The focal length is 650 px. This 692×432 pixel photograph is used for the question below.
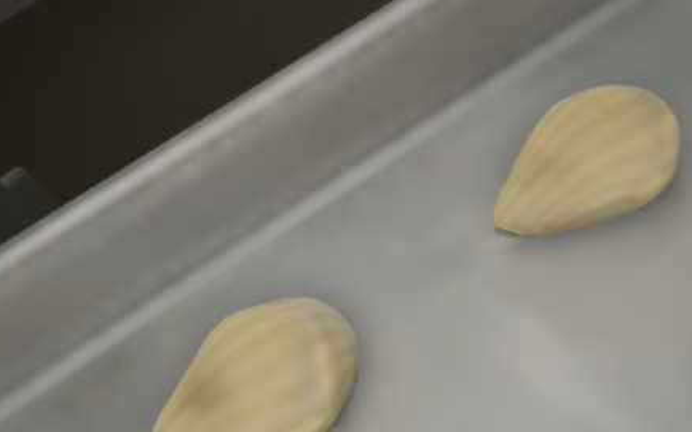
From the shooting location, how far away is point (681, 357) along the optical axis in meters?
0.107

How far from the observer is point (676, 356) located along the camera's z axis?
4.24 inches

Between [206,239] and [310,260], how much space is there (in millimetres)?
24

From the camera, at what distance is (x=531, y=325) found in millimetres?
119

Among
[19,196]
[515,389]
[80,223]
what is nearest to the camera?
[515,389]

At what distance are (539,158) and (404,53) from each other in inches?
1.65

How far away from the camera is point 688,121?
0.137 metres

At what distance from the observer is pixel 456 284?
12.9 centimetres

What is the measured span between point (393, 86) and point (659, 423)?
0.088 metres

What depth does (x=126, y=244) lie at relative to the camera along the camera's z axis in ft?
0.458

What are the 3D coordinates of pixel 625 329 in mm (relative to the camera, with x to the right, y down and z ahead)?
(49, 20, 113)

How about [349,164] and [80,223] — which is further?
[349,164]

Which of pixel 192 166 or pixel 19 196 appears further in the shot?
pixel 19 196

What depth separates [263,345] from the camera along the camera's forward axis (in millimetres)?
114

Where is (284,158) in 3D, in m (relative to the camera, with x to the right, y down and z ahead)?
(-0.014, -0.013, 0.147)

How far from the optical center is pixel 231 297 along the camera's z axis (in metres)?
0.143
